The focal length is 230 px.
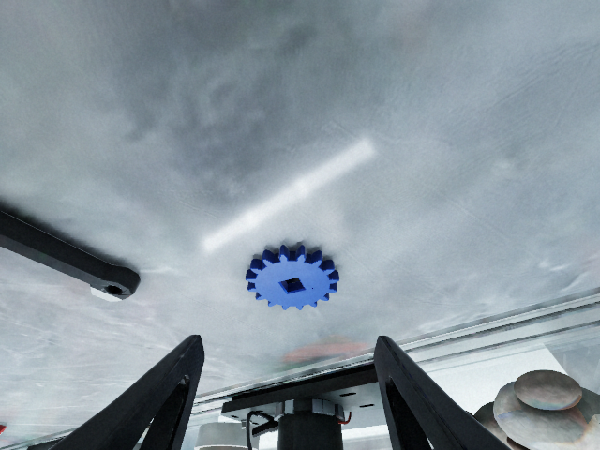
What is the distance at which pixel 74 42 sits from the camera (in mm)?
66

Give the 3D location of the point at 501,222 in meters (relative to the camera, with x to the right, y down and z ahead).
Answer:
(0.095, -0.001, 0.109)

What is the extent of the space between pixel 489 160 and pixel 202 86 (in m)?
0.11

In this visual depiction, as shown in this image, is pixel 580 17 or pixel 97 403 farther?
pixel 97 403

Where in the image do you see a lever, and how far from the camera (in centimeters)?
(55, 252), 10.8 centimeters

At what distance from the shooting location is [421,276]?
0.438 feet

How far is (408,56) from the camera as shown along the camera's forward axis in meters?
0.07

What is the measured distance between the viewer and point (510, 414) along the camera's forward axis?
0.19 meters

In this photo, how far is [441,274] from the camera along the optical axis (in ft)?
0.43

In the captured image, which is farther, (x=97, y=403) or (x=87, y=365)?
(x=97, y=403)

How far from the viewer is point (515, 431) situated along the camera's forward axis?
0.19 metres

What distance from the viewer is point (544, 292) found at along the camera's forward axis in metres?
0.14

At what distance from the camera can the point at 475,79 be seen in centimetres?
7.2

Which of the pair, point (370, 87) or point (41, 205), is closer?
point (370, 87)

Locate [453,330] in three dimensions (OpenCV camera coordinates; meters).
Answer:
(0.114, 0.078, 0.171)

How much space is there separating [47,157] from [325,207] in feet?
0.36

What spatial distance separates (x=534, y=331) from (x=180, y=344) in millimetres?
236

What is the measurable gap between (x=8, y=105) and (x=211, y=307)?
12.9cm

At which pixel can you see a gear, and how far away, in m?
(276, 291), 0.130 m
